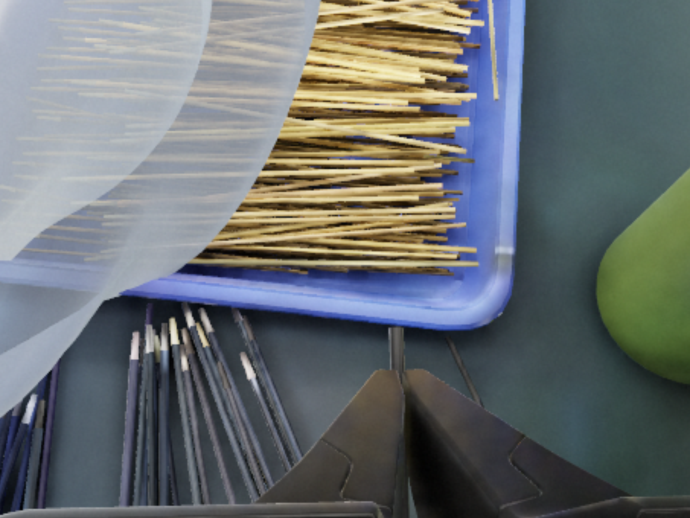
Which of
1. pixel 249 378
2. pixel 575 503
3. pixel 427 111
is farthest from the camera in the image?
pixel 427 111

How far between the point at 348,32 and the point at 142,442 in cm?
18.3

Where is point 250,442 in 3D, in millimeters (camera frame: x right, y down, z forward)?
(-34, 66, 206)

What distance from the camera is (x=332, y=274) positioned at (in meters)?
0.226

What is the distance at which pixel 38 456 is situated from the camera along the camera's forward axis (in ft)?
0.684

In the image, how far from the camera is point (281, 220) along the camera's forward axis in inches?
8.57

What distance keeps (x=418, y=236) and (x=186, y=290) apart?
87 millimetres

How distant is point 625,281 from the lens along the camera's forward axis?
189 millimetres

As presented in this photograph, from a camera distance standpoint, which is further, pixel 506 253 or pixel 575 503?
pixel 506 253

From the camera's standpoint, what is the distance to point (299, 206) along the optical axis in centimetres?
22.9

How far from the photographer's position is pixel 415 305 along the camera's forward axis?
0.196 metres

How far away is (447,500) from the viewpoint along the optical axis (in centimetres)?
7.6

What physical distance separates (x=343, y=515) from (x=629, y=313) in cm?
18.2

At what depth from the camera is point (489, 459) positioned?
0.223ft

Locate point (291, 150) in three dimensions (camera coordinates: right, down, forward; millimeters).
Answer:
(-21, -43, 236)

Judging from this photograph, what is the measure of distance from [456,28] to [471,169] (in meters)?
0.057

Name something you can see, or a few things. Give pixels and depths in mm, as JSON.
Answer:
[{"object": "pale-tipped dark sticks", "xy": [156, 354], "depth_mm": 219}]

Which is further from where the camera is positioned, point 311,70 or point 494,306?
point 311,70
